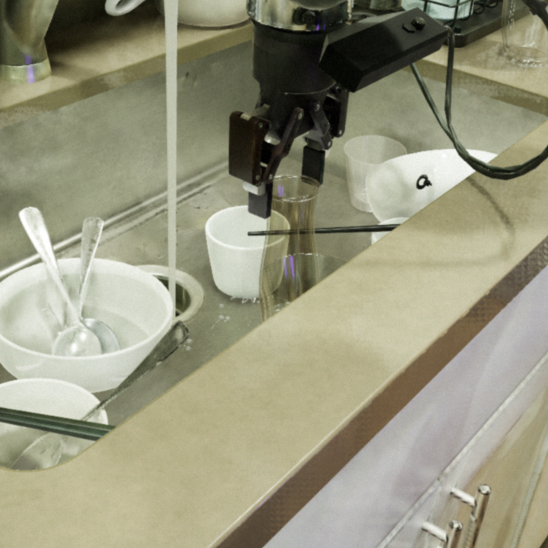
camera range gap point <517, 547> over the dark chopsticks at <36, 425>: 61.5 centimeters
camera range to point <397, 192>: 94.2 centimeters
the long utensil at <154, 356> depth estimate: 66.0 centimeters
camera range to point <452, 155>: 92.1 centimeters
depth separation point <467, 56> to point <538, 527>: 31.3 centimeters
